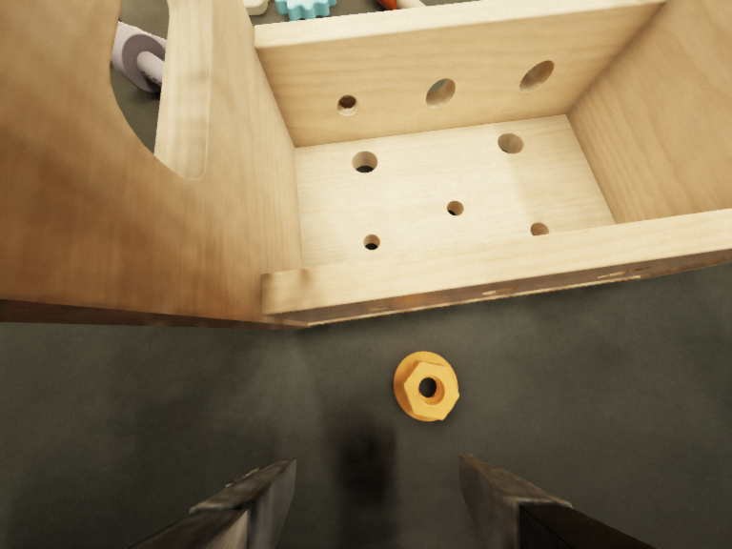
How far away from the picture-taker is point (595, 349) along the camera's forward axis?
125mm

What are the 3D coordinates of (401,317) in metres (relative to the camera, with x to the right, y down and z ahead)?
(0.021, 0.025, 0.131)

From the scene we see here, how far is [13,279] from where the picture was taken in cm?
2.0

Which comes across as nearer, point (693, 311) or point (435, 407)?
point (435, 407)

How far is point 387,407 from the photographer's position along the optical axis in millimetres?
119

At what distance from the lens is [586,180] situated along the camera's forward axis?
0.135 metres

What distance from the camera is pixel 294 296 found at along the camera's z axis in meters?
0.067

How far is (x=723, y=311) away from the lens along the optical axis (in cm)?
13.0

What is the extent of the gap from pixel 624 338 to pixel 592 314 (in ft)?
0.066

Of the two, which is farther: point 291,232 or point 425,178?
point 425,178

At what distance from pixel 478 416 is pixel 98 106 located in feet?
0.529

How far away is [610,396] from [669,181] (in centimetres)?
11.0

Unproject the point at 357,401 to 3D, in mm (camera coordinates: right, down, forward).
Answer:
(-4, 68, 120)

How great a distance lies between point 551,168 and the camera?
5.42 inches

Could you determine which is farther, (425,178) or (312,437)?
(425,178)

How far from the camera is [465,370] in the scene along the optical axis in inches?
4.85

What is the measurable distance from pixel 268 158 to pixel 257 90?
0.090ft

